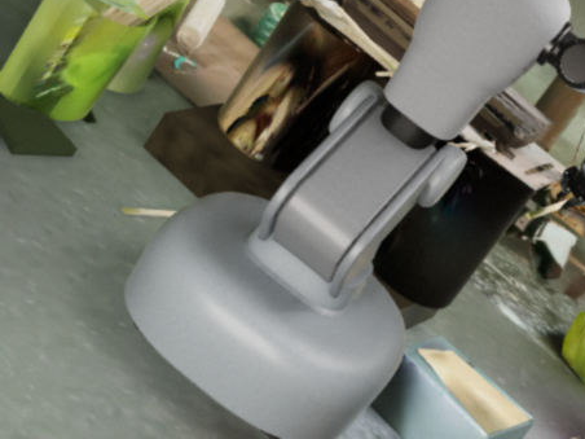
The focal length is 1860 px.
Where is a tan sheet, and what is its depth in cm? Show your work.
Location: (504, 415)
Edges: (419, 348), (509, 427)
Apparent span = √((509 − 419)² + (427 − 348)²) = 120 px
Physical span ≈ 26.6 cm
Depth = focal length × physical span ÷ apparent span = 1860 × 26.6 ÷ 120 = 412.3 cm
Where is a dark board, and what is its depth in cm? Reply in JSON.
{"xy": [52, 141], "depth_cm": 424.8}
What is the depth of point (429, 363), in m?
4.130
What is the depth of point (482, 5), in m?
3.645
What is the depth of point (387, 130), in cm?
380.2
